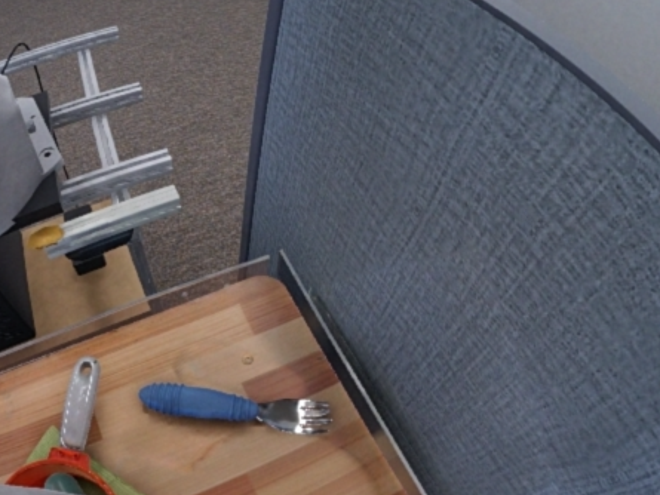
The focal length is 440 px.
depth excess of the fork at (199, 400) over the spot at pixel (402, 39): 6.3 centimeters
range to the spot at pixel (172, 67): 144.0 centimeters
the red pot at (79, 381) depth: 23.7 centimeters
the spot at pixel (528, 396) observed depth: 19.8 centimeters
